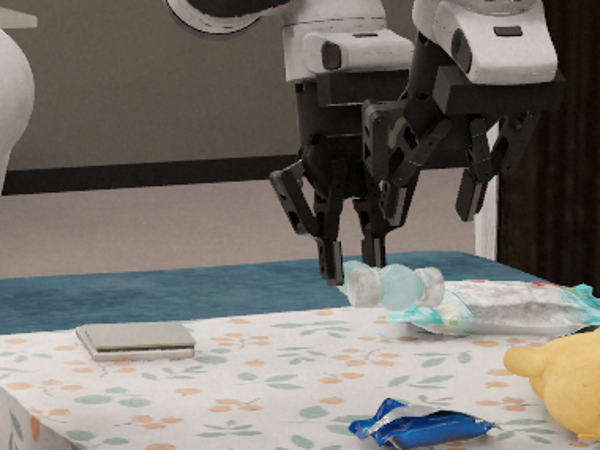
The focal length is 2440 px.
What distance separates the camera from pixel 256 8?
6.624 feet

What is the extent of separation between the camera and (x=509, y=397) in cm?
219.9

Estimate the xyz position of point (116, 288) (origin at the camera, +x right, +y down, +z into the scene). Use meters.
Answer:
(-0.202, 0.069, 2.685)

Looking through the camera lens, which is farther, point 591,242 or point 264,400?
point 591,242

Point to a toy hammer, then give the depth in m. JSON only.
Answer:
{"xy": [390, 281], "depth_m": 1.971}

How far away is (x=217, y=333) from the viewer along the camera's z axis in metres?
2.45

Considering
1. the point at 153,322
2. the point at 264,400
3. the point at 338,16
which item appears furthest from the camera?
the point at 153,322

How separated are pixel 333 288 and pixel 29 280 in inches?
13.45

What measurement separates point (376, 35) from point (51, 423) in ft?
1.43

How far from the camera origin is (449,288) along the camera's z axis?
2.49 metres

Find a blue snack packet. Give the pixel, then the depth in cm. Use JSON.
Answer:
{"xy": [438, 425], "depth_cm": 201.9}

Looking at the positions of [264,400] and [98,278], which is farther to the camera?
[98,278]

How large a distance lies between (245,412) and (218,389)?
91 mm

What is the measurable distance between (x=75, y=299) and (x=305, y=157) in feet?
2.12

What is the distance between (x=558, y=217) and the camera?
10.003ft

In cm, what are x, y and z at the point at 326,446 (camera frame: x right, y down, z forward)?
(2.2, 18.3, 202.9)

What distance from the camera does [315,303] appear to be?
2.61m

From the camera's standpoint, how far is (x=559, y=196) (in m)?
3.04

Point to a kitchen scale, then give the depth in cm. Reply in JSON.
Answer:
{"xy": [114, 337], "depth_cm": 235.9}

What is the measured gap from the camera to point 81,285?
8.864 ft
